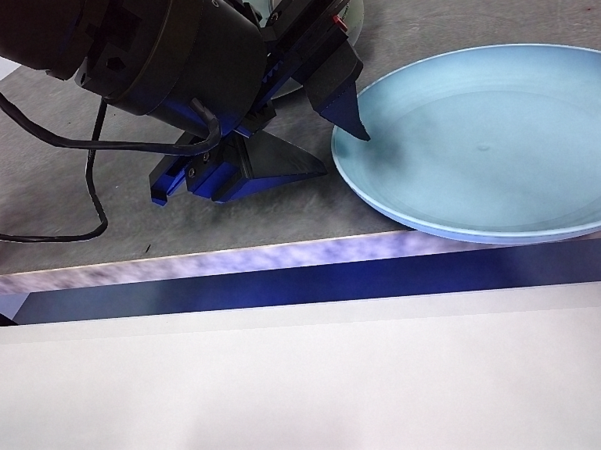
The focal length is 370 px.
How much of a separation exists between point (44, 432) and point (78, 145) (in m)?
0.15

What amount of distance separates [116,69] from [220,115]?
4.1cm

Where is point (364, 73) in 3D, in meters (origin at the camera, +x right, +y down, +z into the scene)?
(0.064, -0.152, 0.367)

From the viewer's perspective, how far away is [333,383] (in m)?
0.17

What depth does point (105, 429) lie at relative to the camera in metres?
0.18

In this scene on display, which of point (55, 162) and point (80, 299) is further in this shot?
point (80, 299)

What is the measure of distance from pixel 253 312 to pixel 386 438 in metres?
0.09

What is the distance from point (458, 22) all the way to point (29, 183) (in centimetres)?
48.6

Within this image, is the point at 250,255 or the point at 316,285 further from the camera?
the point at 316,285

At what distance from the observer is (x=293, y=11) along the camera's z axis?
154mm

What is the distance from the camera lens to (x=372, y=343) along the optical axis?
17.4 cm

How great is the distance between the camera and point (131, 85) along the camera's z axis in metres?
0.13

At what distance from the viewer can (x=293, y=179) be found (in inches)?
8.90

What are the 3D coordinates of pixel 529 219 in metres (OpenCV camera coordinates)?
(0.123, -0.003, 0.196)

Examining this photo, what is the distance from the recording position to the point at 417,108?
293 millimetres

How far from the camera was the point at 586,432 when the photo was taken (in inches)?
5.17

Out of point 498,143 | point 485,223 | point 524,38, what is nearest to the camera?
point 485,223

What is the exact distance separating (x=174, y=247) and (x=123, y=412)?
0.11m

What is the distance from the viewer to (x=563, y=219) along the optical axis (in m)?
0.19

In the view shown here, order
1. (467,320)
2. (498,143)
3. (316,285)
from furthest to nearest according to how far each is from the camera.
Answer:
(316,285)
(498,143)
(467,320)

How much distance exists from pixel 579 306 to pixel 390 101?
199 mm

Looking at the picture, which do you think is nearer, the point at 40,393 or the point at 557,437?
the point at 557,437

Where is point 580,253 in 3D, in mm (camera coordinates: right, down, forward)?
(748, 76, 979)
